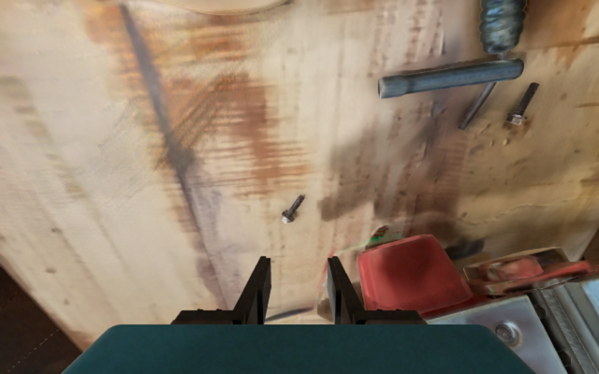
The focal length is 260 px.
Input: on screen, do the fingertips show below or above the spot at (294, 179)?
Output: Below
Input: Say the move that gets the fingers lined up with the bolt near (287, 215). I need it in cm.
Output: Left 1.0 cm, up 2.6 cm
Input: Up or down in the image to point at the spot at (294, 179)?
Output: Up
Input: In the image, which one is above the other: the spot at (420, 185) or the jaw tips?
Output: The spot at (420, 185)
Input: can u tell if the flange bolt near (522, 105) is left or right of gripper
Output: Right
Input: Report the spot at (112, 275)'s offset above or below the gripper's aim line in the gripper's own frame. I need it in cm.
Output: Down 4.5 cm
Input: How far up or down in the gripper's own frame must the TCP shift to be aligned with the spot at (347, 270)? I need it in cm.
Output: Down 4.3 cm
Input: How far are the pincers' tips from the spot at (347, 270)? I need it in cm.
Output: Approx. 11.1 cm
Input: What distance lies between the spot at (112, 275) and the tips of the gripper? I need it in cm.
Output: Approx. 21.2 cm
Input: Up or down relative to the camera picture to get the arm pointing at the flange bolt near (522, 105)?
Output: Up
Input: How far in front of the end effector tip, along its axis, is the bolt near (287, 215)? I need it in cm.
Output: Approx. 5.2 cm
